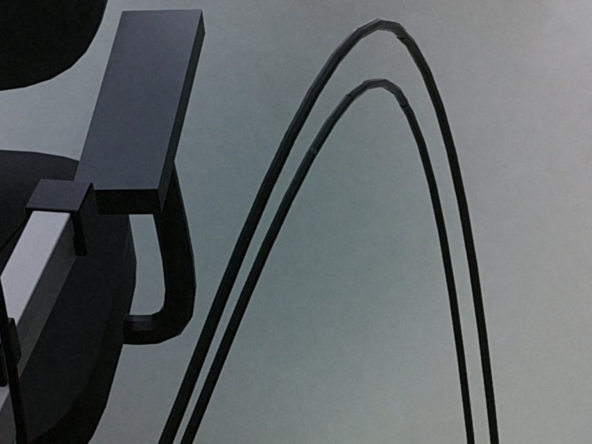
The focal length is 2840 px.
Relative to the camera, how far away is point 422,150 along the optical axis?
1.899 m

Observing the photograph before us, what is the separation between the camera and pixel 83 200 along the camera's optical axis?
1.943 meters

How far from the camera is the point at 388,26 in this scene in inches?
67.98

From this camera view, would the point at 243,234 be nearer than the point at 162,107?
Yes

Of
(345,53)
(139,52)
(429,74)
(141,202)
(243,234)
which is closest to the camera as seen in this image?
(243,234)

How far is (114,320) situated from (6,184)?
0.737ft

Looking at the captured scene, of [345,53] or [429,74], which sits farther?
[429,74]

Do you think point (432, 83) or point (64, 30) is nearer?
point (432, 83)

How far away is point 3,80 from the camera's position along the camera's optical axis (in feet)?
8.550

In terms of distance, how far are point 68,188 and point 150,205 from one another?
30.6cm

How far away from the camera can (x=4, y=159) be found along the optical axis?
2676 millimetres

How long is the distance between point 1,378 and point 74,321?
0.657 meters

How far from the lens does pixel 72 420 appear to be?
7.822 feet

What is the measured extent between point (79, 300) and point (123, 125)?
0.231 metres

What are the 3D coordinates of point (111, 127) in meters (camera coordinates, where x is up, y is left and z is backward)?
(0.077, 0.151, -2.321)

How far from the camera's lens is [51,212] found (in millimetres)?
1938

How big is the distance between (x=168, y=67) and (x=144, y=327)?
0.865 ft

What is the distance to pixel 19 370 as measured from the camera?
1860mm

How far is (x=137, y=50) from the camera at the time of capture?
94.88 inches

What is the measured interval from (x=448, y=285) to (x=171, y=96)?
0.401 m

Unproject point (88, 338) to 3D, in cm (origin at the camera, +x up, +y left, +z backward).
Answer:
(-10.0, 17.9, -245.0)

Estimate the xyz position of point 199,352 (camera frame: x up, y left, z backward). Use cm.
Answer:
(-6.4, 4.7, -138.9)

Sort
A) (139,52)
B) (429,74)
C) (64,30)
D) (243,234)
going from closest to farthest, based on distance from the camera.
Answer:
(243,234)
(429,74)
(139,52)
(64,30)
